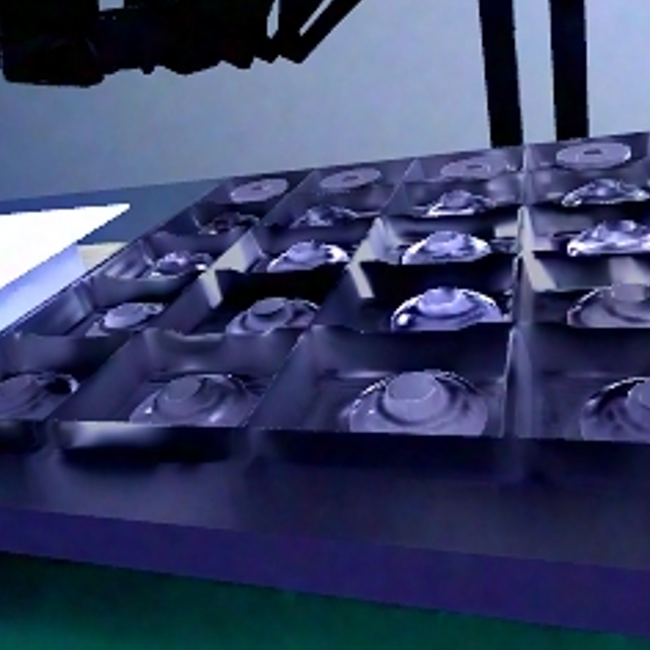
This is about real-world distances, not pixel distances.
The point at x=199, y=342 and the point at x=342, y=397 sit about 2.4 inches from each other.
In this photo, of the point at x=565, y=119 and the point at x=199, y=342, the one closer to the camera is the point at x=199, y=342.
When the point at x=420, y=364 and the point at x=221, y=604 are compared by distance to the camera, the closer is the point at x=221, y=604.
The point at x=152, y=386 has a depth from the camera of 9.0 inches.
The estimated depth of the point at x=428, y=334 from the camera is 8.0 inches.
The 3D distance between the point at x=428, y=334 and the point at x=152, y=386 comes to 3.9 inches.
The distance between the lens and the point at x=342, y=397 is 7.9 inches.
